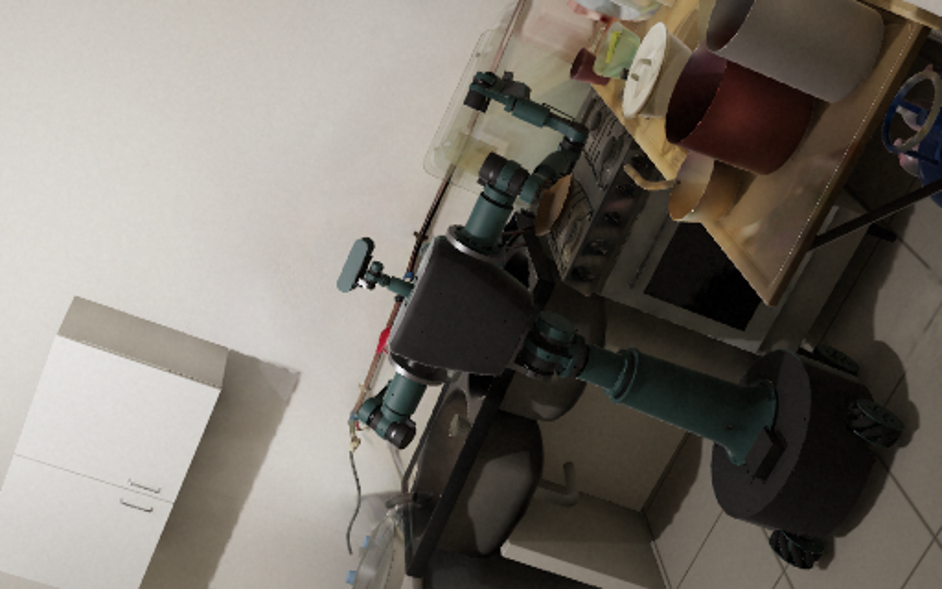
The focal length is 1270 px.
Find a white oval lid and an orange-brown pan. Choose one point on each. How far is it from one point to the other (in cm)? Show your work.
White oval lid: at (648, 54), depth ≈ 311.0 cm
Orange-brown pan: at (720, 183), depth ≈ 251.0 cm
Difference across the image ≈ 37.2 cm
Depth difference = 311.0 - 251.0 = 60.0 cm
Total distance = √(difference across the image² + depth difference²) = √(37.2² + 60.0²) = 70.6 cm
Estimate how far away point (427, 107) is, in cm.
393.3
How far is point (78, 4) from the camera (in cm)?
371.5
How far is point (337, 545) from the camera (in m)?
4.590
